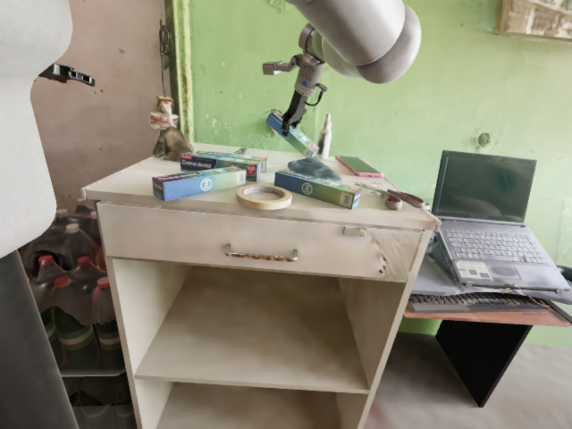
Which sits in front relative to the camera, the grey laptop at (480, 192) or the cream masking tape roll at (244, 199)?
the cream masking tape roll
Find the depth of the crumpled grey-brown cloth at (176, 146).
71.7 cm
Tell me the distance from the viewpoint to the white wooden furniture at (288, 243).
51.7 cm
Verify: the spot at (413, 39) has smaller depth from the camera than the blue green toothpaste box at (172, 190). Reply YES or NO.
YES
Is the spot at (515, 165) further away from the camera than the spot at (122, 159)? Reply YES or NO.
NO
What distance separates the spot at (189, 408) from the camera?
94.5 cm
Is it the spot at (266, 190) or the spot at (382, 392) that's closer to the camera?
the spot at (266, 190)
